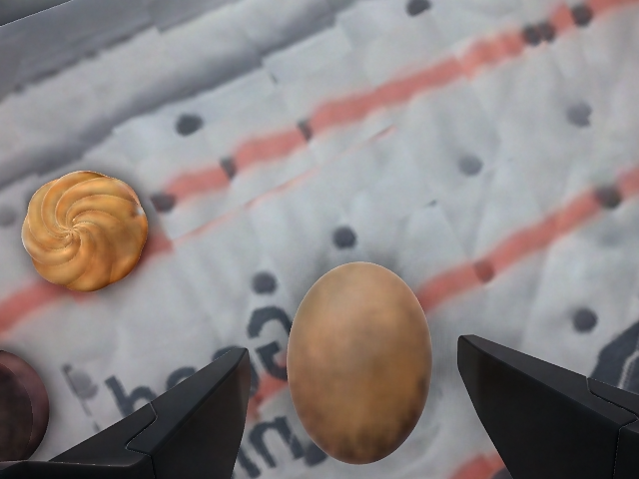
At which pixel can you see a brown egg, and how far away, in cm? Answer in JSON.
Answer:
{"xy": [350, 397], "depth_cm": 9.5}

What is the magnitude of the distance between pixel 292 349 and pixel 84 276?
79 mm

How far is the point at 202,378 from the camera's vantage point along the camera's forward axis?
8.3 centimetres

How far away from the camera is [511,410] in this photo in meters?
0.081

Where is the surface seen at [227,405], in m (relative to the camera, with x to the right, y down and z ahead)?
(-0.021, 0.037, 0.084)

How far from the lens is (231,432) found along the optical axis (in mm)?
86

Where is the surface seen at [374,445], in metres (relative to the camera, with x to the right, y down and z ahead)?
(0.014, 0.054, 0.099)

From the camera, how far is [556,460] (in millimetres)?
69

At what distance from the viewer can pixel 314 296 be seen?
10.8cm

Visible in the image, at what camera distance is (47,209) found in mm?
130

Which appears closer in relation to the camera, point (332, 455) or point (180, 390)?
point (180, 390)

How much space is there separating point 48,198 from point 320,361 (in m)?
0.109

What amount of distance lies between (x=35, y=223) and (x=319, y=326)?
10.6 cm

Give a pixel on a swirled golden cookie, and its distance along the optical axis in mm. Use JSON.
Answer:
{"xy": [96, 215], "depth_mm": 129}

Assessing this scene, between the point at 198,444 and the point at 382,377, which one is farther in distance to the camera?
the point at 382,377

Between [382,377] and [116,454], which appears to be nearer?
[116,454]

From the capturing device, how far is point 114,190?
133mm

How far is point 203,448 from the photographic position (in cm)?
7.2
